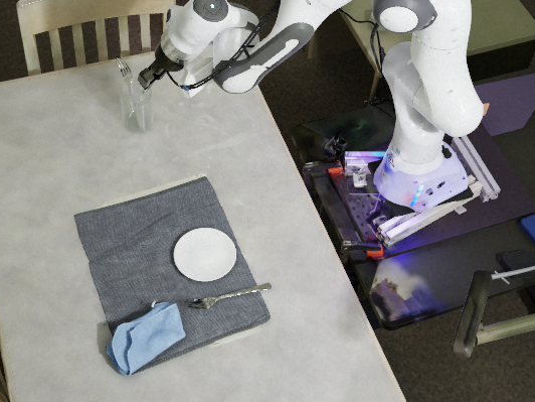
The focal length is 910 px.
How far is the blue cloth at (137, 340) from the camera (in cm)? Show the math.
Real size ≈ 16.5 cm
Edge pixels: (111, 359), (178, 312)
Size in pixels = sqrt((178 - 111)^2 + (359 - 312)^2) = 82 px
Depth = focal length * real size / size in pixels = 910 * 16.5 / 82 = 183.1 cm
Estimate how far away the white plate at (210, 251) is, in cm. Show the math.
Real size ≈ 13.9 cm
Edge pixels: (174, 254), (236, 254)
Size in pixels = 236 - 174 = 62 px
Depth = focal length * real size / size in pixels = 910 * 13.9 / 62 = 204.0 cm
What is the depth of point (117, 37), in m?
3.531
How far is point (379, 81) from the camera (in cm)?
294.1
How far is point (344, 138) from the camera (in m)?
2.336
